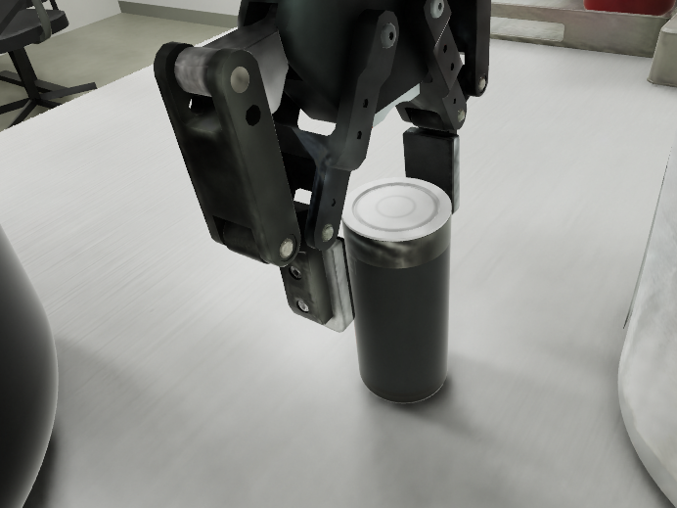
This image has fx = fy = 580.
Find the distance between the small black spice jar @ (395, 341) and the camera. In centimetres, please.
22.6 centimetres

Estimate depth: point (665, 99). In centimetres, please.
45.2 centimetres

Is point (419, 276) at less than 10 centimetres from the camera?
No

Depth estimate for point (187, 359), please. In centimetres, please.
28.5 centimetres

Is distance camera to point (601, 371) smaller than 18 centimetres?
No

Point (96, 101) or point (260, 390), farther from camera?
Point (96, 101)

